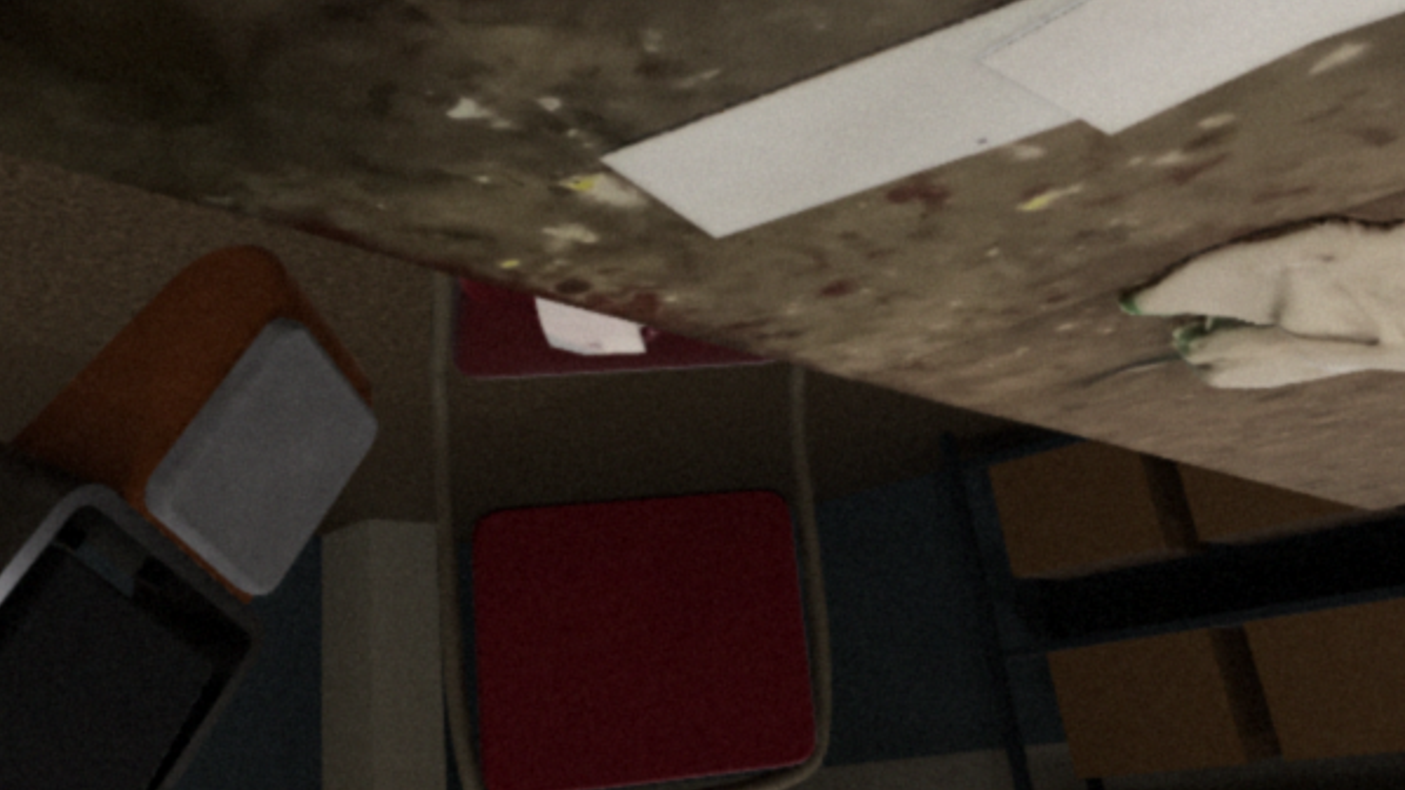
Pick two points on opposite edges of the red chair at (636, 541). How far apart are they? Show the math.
Real size ≈ 44.1 cm
Edges: (437, 551), (817, 532)
Apparent size = √((817 − 437)² + (551 − 532)²) = 380 px
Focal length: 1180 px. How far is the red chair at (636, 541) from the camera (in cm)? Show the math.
Distance = focal length × real size ÷ apparent size = 1180 × 44.1 ÷ 380 = 136.9 cm
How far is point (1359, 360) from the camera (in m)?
0.619
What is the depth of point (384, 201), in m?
0.407
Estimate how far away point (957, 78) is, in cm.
36.9
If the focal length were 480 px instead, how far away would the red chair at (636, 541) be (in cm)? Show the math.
Distance = focal length × real size ÷ apparent size = 480 × 44.1 ÷ 380 = 55.7 cm
